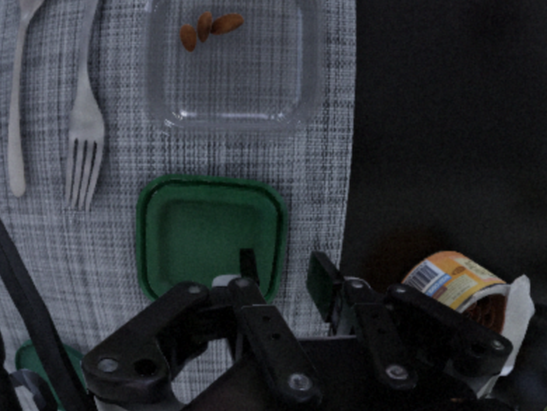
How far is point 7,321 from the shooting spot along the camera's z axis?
0.625 ft

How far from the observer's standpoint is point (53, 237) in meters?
0.181

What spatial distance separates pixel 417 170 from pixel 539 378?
0.195 metres

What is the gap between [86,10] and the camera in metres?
0.136

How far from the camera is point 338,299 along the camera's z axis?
13.2 cm

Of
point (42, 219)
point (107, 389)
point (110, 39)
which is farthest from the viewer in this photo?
point (42, 219)

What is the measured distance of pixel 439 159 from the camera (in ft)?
0.675

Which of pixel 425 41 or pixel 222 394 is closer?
pixel 222 394

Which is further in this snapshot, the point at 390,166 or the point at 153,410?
the point at 390,166

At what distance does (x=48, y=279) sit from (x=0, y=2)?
19.9 centimetres

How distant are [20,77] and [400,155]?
0.803 feet

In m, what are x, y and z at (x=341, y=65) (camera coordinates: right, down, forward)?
(0.041, -0.083, 0.179)

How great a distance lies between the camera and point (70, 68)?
15.6 cm

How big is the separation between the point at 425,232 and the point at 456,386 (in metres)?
0.159

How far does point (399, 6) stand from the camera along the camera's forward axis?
0.574 ft

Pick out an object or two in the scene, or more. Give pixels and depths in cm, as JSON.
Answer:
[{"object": "small clear lunchbox", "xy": [277, 96], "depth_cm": 17.7}, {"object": "fork", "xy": [84, 103], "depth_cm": 15.7}]

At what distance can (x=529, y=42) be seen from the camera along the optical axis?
19.3 cm

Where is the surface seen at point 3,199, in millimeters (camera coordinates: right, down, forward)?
(-182, -3, 168)
